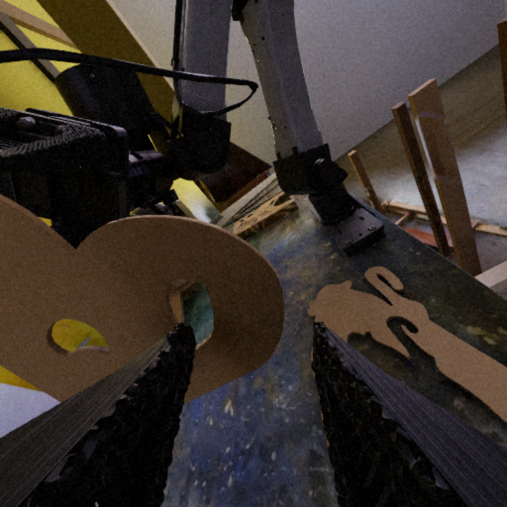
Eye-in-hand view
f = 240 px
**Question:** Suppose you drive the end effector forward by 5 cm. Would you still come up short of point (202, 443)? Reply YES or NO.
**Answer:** YES

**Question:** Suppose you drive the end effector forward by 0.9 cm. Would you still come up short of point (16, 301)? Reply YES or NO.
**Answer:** YES

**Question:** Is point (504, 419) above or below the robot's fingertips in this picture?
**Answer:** below

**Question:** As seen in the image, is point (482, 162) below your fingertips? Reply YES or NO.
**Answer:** NO

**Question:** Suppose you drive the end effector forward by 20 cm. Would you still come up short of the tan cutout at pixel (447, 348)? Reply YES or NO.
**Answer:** NO

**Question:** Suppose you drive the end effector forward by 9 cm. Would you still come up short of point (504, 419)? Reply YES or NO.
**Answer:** NO

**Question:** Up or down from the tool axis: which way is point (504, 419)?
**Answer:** down

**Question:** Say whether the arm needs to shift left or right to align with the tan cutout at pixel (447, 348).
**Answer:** right

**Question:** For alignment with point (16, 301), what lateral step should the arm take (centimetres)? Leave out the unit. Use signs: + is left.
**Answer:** +11.6

